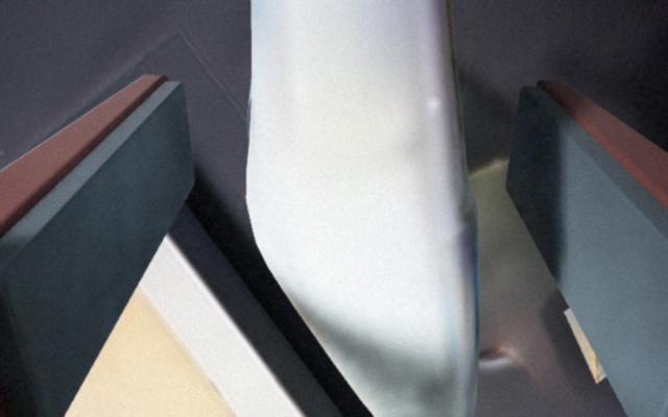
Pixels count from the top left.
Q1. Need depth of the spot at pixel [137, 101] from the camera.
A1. approximately 8.8 cm

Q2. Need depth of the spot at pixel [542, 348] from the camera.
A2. approximately 25.3 cm

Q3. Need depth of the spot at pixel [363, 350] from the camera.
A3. approximately 6.2 cm

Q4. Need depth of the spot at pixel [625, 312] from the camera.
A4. approximately 6.1 cm

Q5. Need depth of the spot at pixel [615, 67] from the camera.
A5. approximately 23.7 cm

